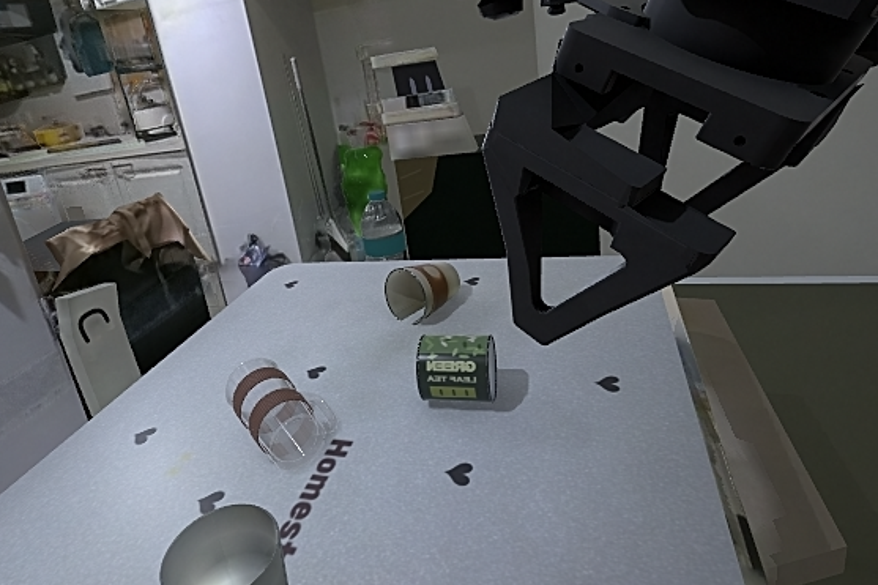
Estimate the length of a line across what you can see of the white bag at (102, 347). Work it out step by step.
Actual size ~ 14.7 cm
Edge pixels: (69, 357), (129, 341)
Apparent size = sqrt((129 - 69)**2 + (357 - 341)**2) = 62 px
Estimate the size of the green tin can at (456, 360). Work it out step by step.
Actual size ~ 7.0 cm
Edge pixels: (456, 335), (456, 401)
Apparent size = 401 - 335 = 66 px
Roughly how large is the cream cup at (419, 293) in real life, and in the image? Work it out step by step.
Actual size ~ 11.6 cm
Edge pixels: (386, 300), (460, 286)
Apparent size = sqrt((460 - 386)**2 + (300 - 286)**2) = 75 px
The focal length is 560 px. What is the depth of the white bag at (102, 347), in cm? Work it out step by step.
Depth = focal length * actual size / apparent size = 560 * 14.7 / 62 = 132.8 cm
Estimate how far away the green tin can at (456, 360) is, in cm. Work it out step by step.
Depth = focal length * actual size / apparent size = 560 * 7.0 / 66 = 59.4 cm
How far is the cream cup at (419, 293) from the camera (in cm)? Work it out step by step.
Depth = focal length * actual size / apparent size = 560 * 11.6 / 75 = 86.6 cm
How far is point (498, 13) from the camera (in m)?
0.218
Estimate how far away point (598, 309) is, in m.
0.170
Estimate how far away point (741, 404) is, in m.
0.869
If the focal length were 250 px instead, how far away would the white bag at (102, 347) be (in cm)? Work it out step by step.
Depth = focal length * actual size / apparent size = 250 * 14.7 / 62 = 59.3 cm
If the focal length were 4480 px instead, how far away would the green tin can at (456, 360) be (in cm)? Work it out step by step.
Depth = focal length * actual size / apparent size = 4480 * 7.0 / 66 = 475.2 cm
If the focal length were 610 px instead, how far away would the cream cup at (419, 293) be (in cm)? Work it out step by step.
Depth = focal length * actual size / apparent size = 610 * 11.6 / 75 = 94.3 cm
